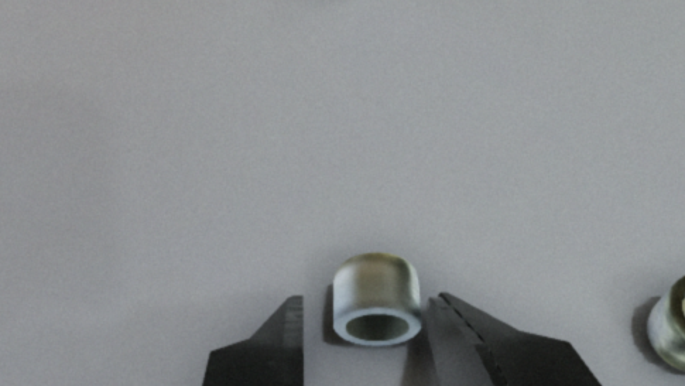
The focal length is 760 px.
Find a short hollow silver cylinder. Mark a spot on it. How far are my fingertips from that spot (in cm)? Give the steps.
Where the fingertips would meet: pixel (365, 309), depth: about 13.7 cm
Short hollow silver cylinder: pixel (369, 301), depth: about 12.4 cm
Forward = object depth - fingertip depth = 12.4 - 13.7 = -1.3 cm
Right of the fingertips: about -0.1 cm
Down from the fingertips: about -0.2 cm
Total distance = sqrt(forward^2 + right^2 + down^2) = sqrt((-1.3)^2 + (-0.1)^2 + (-0.2)^2) = 1.3 cm
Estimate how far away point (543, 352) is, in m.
0.10
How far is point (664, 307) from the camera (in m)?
0.13
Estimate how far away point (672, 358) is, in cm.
13.0
